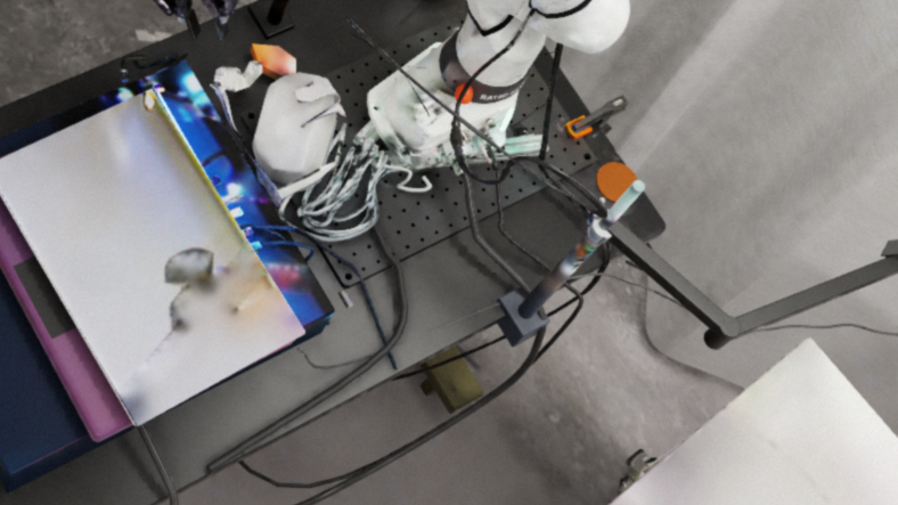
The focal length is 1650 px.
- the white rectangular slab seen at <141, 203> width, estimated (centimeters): 30
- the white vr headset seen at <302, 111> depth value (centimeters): 231
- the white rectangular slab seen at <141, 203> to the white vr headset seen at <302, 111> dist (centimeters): 28
